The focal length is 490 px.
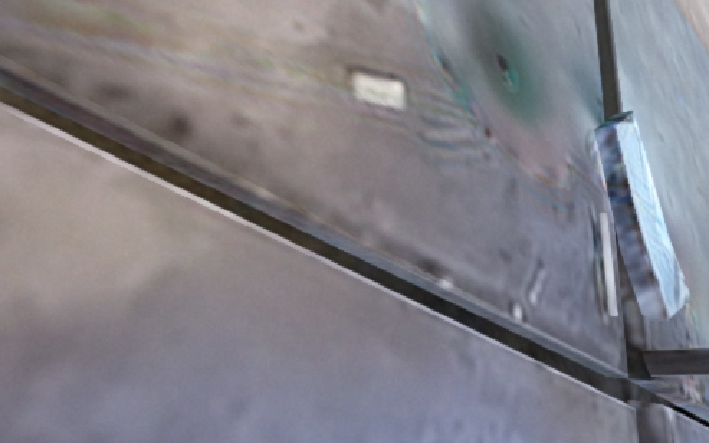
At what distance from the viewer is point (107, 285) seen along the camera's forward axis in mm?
138

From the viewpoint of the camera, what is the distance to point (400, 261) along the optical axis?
9.34 inches

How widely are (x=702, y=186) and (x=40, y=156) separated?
69.2cm

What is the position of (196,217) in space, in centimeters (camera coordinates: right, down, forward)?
(-5.5, -0.2, 16.2)

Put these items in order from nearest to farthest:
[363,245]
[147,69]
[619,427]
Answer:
[147,69] → [363,245] → [619,427]

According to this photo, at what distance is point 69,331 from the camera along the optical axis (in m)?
0.130

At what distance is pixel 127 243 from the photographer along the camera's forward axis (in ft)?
0.471

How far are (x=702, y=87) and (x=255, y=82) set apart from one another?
2.605 ft

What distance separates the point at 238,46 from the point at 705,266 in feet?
1.800

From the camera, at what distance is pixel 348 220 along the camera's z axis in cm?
21.6

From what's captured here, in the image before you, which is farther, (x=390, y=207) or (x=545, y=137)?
(x=545, y=137)

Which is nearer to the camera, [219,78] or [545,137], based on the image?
[219,78]

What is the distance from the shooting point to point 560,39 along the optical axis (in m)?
0.430

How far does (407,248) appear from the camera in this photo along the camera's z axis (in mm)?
242

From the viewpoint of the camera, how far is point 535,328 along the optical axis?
1.031 ft

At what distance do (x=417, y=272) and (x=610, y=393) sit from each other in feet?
0.742

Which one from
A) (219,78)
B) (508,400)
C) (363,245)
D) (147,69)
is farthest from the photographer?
(508,400)

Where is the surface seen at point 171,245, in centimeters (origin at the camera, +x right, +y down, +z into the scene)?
(-6.0, 0.7, 15.4)

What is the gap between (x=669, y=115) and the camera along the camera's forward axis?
607mm

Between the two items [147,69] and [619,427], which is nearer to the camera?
[147,69]

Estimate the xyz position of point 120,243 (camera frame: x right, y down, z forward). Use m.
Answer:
(-0.072, 0.006, 0.142)

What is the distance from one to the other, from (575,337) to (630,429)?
0.249 feet

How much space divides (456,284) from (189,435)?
0.151 metres
